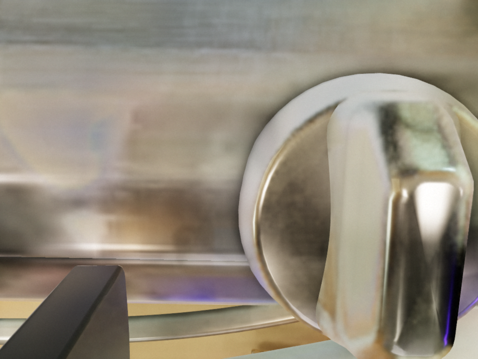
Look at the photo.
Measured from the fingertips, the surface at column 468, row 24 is 6.1 cm away.
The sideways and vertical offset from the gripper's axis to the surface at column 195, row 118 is 2.1 cm left and 3.1 cm up.
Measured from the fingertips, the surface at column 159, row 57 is 5.4 cm away.
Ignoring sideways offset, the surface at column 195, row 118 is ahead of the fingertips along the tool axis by 1.6 cm.
